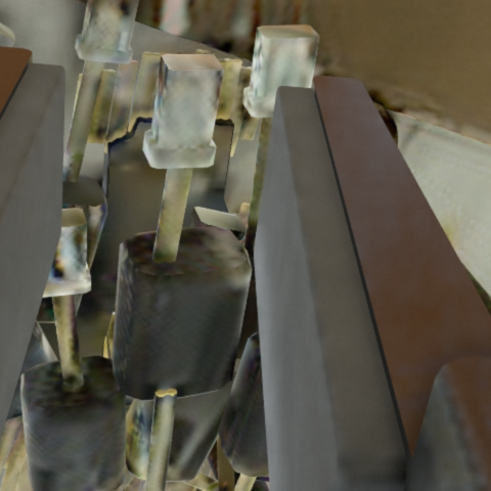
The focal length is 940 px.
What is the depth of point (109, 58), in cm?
12.9
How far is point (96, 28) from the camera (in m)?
0.126
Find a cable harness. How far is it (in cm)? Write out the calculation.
Pixel: (182, 358)
Edges: (117, 268), (250, 277)
Span in the image = √((250 − 117)² + (277 − 268)²) = 133 px
Physical span ≈ 1.7 cm
Depth = focal length × physical span / span in the image = 940 × 1.7 / 133 = 12.0 cm
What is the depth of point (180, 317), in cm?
11.6
